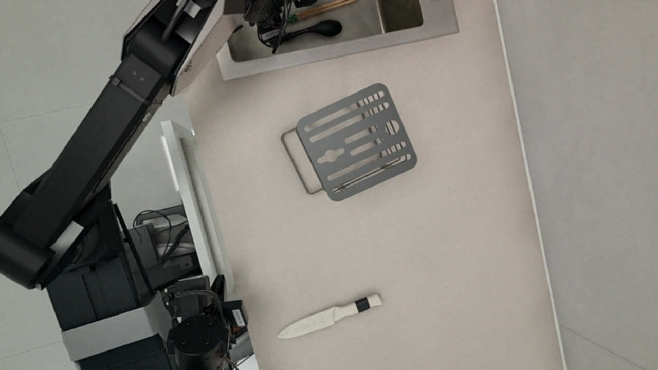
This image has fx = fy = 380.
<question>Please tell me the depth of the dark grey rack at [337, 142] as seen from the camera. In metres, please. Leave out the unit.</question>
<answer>0.487</answer>
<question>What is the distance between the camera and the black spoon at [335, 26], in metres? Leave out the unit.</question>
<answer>0.855</answer>
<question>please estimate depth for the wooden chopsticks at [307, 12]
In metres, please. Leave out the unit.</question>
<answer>0.853</answer>
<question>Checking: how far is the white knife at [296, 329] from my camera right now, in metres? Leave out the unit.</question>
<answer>0.695</answer>
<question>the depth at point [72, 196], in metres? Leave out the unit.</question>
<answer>0.450</answer>
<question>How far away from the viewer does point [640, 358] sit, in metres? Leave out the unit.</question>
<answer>0.620</answer>
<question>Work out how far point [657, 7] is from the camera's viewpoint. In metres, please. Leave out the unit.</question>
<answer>0.469</answer>
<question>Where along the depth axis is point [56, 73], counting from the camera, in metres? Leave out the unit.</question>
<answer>1.326</answer>
